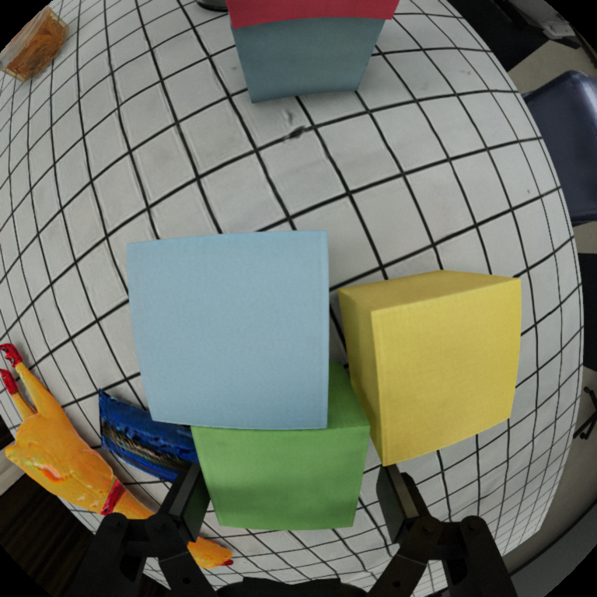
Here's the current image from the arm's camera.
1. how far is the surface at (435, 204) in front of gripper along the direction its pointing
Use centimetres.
5.1 centimetres
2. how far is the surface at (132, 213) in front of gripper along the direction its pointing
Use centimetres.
4.8 centimetres
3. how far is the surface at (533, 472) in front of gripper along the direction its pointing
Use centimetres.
5.3 centimetres
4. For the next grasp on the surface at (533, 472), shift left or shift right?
right
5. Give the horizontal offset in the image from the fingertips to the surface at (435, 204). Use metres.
right 0.089 metres
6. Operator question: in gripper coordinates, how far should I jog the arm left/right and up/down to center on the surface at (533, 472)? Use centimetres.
right 29.8 centimetres; down 13.8 centimetres
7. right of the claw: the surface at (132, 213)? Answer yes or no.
no
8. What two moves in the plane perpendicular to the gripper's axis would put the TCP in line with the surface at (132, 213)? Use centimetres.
left 10.6 centimetres; up 14.0 centimetres
